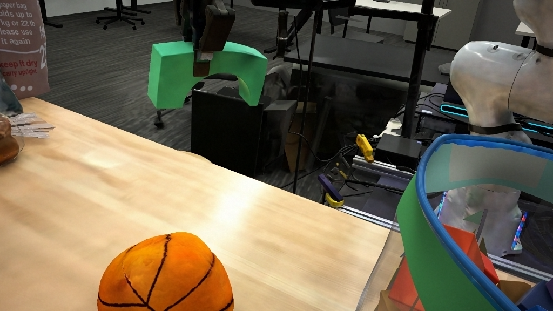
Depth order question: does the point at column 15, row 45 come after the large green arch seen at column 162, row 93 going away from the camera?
Yes

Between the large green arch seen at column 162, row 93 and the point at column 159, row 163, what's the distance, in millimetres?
Taking depth into account, the large green arch seen at column 162, row 93 and the point at column 159, row 163 are 363 millimetres apart.

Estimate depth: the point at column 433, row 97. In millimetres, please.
The camera sees the point at column 433, row 97 at a depth of 1547 millimetres.

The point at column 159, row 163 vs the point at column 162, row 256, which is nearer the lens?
Between the point at column 159, row 163 and the point at column 162, row 256, the lens is nearest to the point at column 162, row 256.

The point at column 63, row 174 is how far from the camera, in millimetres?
The point at column 63, row 174 is at a depth of 828 millimetres.

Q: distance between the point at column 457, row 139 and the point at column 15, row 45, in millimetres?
Measured point to point, the point at column 457, row 139 and the point at column 15, row 45 are 1069 millimetres apart.

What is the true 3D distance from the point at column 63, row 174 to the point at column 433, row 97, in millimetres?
The 3D distance between the point at column 63, row 174 and the point at column 433, row 97 comes to 1189 millimetres.

